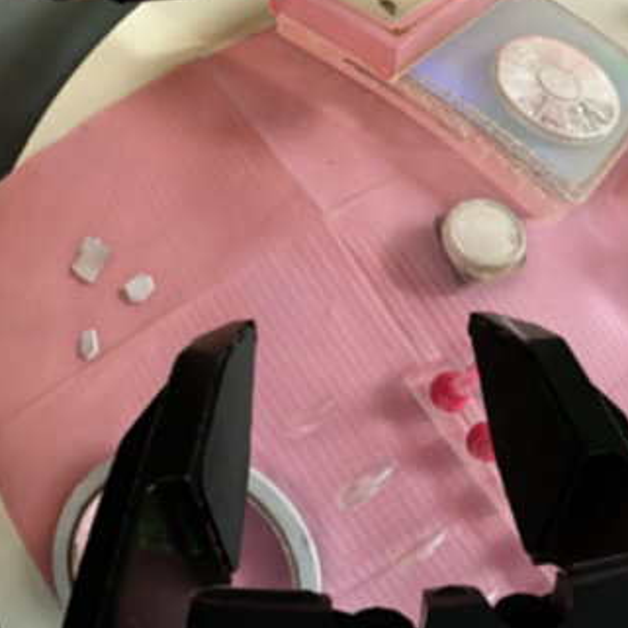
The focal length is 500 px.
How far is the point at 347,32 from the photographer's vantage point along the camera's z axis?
173 mm

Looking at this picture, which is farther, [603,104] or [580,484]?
[603,104]

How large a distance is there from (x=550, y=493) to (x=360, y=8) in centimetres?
18.5

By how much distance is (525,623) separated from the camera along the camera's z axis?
2.8 cm

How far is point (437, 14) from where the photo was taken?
0.546ft

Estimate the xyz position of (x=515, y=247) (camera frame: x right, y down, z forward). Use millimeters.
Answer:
(73, -24, 169)

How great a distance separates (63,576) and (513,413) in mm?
160

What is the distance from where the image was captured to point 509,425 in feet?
0.263

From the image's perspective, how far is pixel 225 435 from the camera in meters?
0.073

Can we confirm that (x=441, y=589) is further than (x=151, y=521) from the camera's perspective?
No

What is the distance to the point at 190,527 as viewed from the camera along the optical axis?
0.061 m

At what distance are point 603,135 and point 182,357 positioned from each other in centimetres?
18.2

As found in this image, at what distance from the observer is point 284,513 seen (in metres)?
0.150

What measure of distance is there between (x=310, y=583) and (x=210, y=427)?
107mm

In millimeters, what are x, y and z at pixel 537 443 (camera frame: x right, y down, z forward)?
(33, 20, 68)

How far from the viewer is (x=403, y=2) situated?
0.172 m

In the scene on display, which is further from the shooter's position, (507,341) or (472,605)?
(507,341)
